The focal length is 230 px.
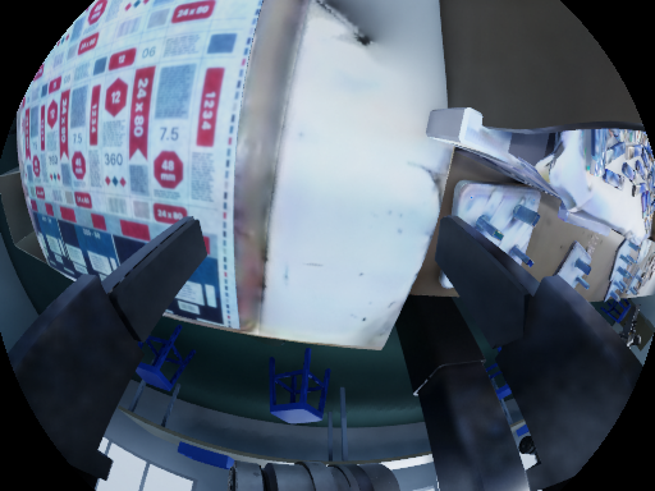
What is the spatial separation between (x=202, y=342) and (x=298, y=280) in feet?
5.71

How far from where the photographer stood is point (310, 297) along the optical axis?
0.921ft

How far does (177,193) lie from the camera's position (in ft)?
0.69

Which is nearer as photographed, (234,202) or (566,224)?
(234,202)

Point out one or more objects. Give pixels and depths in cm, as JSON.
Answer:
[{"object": "white rectangular slab", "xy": [371, 118], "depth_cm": 18.4}, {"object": "pale square plate", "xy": [572, 269], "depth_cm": 29.6}]

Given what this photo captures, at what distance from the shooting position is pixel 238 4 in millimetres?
120

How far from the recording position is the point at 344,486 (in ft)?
0.38

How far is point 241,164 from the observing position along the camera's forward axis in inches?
8.01

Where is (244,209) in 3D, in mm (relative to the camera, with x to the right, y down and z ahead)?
(-84, -37, 226)

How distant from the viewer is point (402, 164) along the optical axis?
0.20m

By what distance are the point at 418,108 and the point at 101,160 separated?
14.48 inches

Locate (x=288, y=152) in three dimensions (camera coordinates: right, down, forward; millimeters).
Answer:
(-35, -84, 198)

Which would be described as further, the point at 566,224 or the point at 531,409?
the point at 566,224

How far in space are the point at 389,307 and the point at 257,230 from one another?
19.2 cm

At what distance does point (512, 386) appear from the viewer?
3.3cm

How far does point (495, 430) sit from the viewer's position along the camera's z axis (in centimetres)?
27.8

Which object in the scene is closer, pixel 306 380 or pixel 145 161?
pixel 145 161

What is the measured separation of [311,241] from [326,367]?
170.7cm
